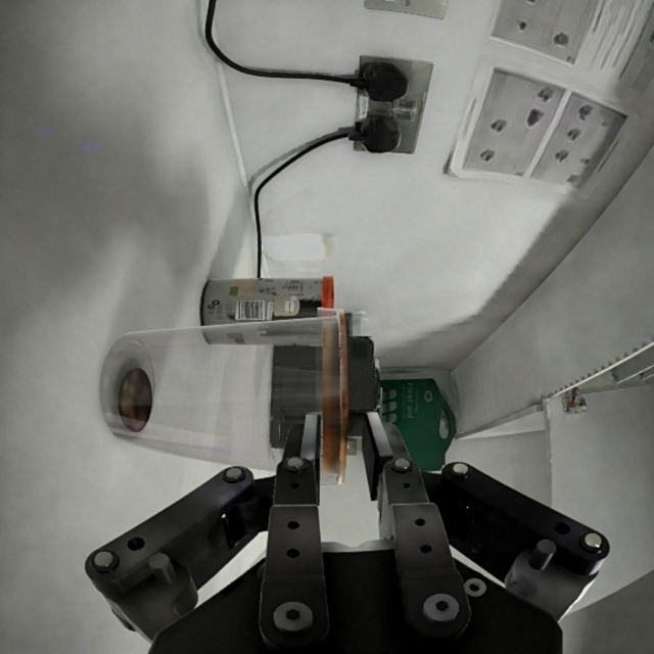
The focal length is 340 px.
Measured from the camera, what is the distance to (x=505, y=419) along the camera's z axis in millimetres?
852

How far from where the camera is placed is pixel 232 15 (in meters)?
0.243

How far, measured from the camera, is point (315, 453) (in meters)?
0.111

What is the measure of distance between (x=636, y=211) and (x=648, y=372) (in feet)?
1.885

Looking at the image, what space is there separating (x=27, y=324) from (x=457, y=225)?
0.612 meters

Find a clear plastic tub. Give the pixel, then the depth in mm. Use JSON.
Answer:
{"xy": [181, 384], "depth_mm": 154}

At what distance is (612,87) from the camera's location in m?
0.257

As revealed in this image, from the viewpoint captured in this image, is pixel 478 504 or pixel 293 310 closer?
pixel 478 504

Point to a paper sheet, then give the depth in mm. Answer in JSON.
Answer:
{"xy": [546, 142], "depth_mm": 372}

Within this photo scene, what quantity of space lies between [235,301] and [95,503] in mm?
225

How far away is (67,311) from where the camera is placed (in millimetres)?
133

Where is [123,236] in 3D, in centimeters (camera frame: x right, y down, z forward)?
(-12.7, -5.7, 18.1)

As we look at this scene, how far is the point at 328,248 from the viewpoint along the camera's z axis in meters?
0.637

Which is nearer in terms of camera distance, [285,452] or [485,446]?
[285,452]

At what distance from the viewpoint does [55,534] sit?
102 millimetres

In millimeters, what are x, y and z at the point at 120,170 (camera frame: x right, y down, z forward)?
(-127, -97, 167)

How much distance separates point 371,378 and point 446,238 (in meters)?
0.354

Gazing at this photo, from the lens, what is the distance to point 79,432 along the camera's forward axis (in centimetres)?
13.7

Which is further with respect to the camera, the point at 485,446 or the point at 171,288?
the point at 485,446
